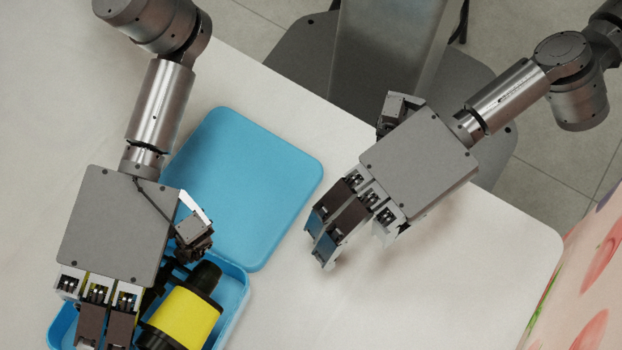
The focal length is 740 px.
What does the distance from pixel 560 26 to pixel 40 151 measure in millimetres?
1540

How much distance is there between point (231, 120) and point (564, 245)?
51.5 cm

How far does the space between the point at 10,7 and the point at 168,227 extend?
0.568 metres

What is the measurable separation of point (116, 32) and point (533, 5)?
1.368m

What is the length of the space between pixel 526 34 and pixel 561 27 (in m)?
0.106

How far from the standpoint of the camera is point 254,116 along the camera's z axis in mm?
1053

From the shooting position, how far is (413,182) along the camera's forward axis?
82.6 cm

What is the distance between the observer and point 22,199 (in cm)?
98.3

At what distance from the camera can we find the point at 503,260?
987 millimetres

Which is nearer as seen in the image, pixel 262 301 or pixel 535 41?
pixel 262 301

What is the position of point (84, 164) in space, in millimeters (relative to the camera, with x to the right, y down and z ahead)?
(-309, -14, 1008)

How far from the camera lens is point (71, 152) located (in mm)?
1014

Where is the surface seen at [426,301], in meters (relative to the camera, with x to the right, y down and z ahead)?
(0.150, 0.165, 0.959)

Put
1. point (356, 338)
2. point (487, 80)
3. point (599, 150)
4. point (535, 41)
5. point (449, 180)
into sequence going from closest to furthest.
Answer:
point (449, 180), point (356, 338), point (487, 80), point (599, 150), point (535, 41)

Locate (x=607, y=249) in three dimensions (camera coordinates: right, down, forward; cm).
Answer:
(30.5, 7.6, 76.0)

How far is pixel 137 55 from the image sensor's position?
3.548 ft

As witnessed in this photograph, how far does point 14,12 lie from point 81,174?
291 millimetres

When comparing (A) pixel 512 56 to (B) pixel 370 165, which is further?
(A) pixel 512 56

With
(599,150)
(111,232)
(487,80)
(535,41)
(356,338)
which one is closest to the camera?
(111,232)

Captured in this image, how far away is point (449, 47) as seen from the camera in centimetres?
151.6

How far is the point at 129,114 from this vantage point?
1042mm

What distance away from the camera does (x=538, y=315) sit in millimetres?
967
